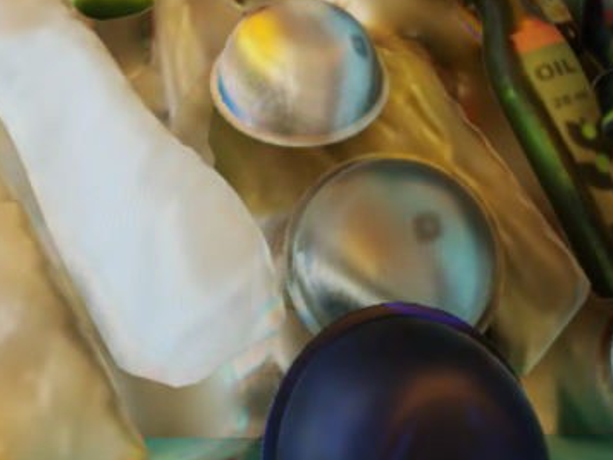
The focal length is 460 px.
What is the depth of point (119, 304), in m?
0.106
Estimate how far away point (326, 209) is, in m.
0.112
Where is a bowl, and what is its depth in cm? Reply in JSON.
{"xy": [395, 226], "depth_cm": 10.6}
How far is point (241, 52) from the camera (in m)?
0.131
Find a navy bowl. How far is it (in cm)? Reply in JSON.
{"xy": [398, 407], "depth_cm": 7.5}
